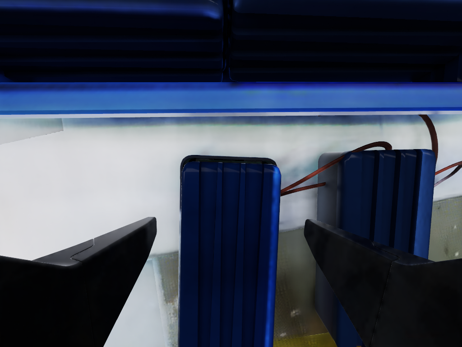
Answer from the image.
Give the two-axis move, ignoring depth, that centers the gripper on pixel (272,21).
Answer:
0.021 meters to the right, 0.109 meters up
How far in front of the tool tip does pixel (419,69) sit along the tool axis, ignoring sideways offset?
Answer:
~0.039 meters
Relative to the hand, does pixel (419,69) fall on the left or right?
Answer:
Right
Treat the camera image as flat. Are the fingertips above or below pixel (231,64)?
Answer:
Below
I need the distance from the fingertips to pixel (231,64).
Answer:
~0.106 meters
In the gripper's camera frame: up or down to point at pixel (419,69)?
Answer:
Up
